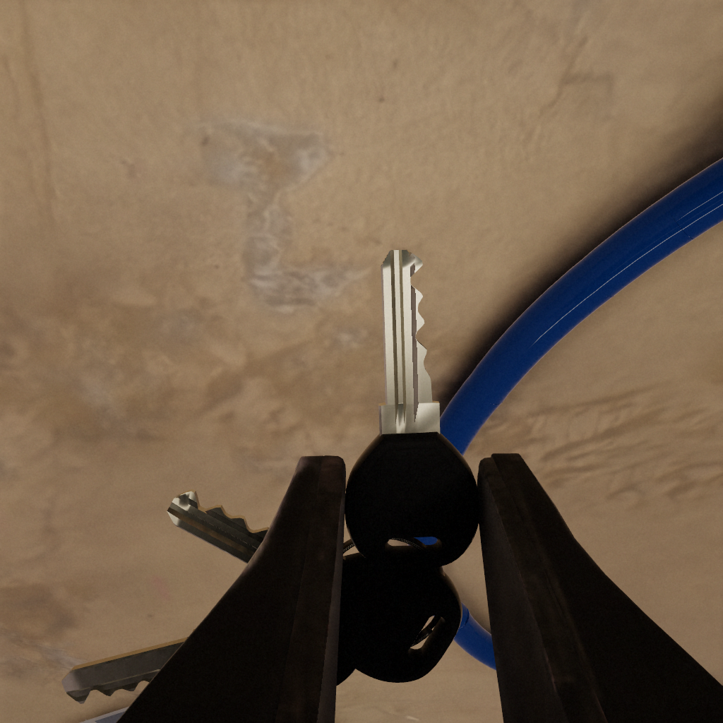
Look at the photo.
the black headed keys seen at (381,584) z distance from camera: 13 cm.
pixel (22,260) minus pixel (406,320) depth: 8 cm.
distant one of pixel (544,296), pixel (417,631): Pixel (544,296).
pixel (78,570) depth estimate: 31 cm.
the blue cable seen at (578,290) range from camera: 19 cm.
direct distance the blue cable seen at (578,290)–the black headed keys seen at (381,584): 10 cm.
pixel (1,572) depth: 31 cm.
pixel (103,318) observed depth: 22 cm.
